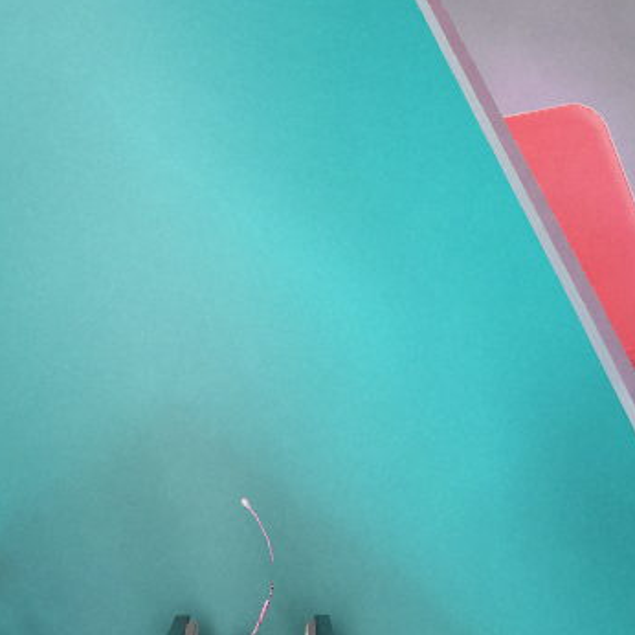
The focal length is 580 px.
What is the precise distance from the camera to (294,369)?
18.5cm

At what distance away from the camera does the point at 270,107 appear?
214 mm

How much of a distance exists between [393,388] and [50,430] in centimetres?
10.9

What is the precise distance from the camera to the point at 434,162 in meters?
0.21

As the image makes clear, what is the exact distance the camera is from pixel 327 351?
18.7 centimetres

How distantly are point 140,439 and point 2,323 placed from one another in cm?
6.0

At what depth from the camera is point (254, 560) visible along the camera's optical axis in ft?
0.55

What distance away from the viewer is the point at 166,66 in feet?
0.71

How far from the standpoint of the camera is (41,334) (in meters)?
0.18

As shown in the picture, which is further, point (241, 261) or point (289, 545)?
point (241, 261)

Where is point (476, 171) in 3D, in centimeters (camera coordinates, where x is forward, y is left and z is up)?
(21.0, -5.5, 5.0)

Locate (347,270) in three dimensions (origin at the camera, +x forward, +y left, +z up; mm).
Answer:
(196, -10, 15)

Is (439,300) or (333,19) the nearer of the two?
(439,300)

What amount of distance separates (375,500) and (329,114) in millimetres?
134

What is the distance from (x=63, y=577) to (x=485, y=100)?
216 millimetres

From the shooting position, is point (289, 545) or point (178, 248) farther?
point (178, 248)

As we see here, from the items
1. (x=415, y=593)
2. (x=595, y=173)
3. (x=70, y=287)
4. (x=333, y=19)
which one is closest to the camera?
(x=415, y=593)

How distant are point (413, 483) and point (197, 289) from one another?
0.09 meters

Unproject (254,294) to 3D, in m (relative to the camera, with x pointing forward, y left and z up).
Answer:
(0.192, 0.021, 0.007)

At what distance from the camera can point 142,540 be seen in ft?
0.55

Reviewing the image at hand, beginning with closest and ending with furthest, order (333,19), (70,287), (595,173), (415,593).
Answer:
1. (415,593)
2. (70,287)
3. (333,19)
4. (595,173)

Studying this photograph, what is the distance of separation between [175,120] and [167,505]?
5.23 inches

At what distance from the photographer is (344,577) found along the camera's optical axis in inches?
6.54
